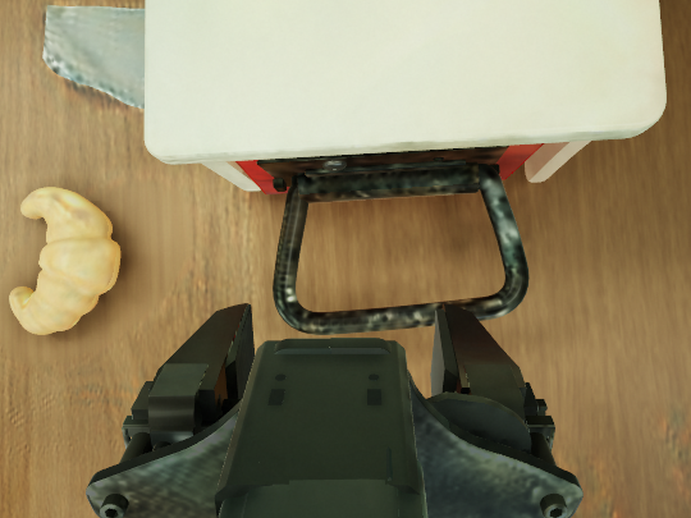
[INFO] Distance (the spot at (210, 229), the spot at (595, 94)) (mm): 179
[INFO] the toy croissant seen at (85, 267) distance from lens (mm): 266
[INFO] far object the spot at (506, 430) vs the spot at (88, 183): spot at (88, 183)
